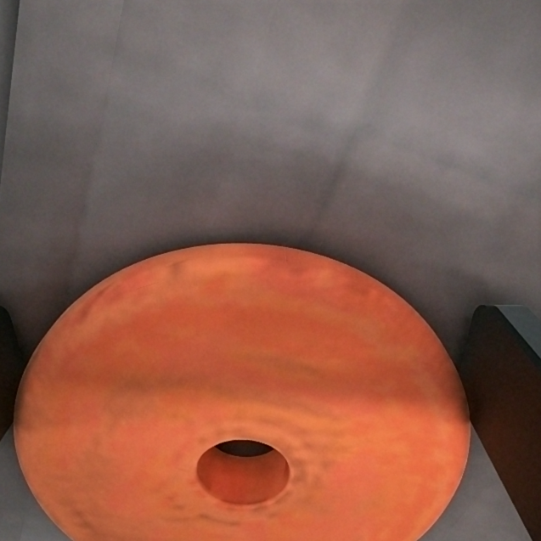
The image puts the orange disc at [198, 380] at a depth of 76 mm.
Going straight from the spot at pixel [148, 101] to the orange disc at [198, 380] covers 45 mm.
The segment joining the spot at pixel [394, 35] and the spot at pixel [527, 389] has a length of 54 mm.
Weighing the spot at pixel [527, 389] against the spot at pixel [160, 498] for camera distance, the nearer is the spot at pixel [527, 389].
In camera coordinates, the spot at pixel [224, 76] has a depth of 68 mm.
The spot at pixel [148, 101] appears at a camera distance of 69 mm.
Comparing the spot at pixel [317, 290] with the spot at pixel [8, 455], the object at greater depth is the spot at pixel [8, 455].
